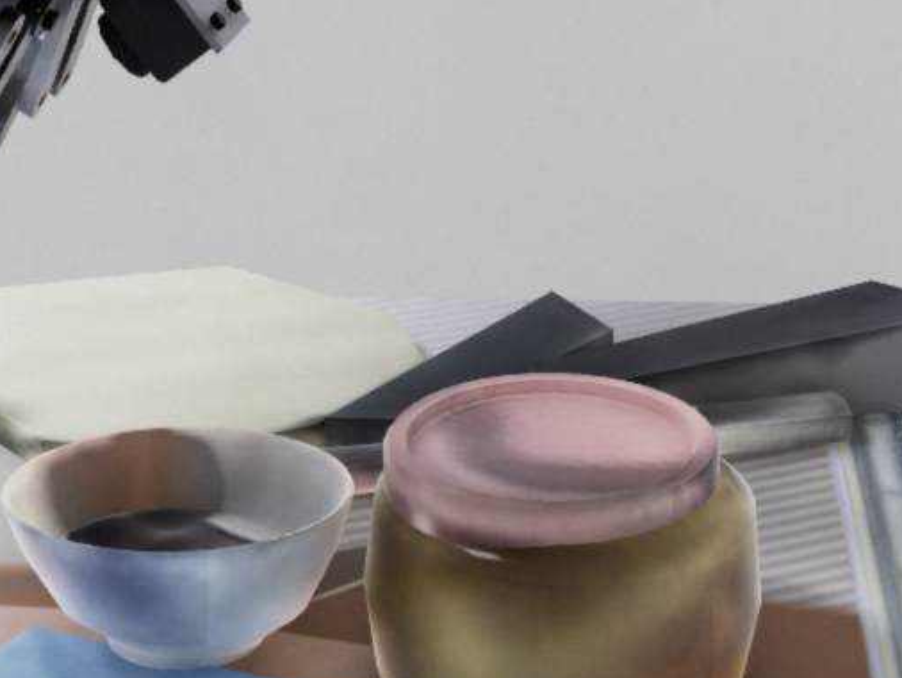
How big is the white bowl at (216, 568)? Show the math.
True span ≈ 9.2 cm
Edge pixels: (20, 547), (336, 547)
Span in the image = 336 - 20 = 316 px
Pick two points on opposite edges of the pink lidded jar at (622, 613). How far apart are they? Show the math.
True span ≈ 10.8 cm
Edge pixels: (371, 624), (759, 608)
Span in the image = √((759 - 371)² + (624 - 608)²) = 388 px
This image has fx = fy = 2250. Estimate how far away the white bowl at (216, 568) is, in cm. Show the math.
Distance from the camera = focal length · true span / span in the image = 2250 · 9.2 / 316 = 65.5 cm
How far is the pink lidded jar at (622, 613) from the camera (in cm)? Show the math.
Distance from the camera = focal length · true span / span in the image = 2250 · 10.8 / 388 = 62.6 cm
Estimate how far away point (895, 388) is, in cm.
82.2
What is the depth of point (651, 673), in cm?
60.4
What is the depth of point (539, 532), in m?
0.60
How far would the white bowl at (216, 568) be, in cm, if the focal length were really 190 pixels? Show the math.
Distance from the camera = focal length · true span / span in the image = 190 · 9.2 / 316 = 5.5 cm
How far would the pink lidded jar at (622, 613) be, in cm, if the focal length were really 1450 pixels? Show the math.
Distance from the camera = focal length · true span / span in the image = 1450 · 10.8 / 388 = 40.4 cm
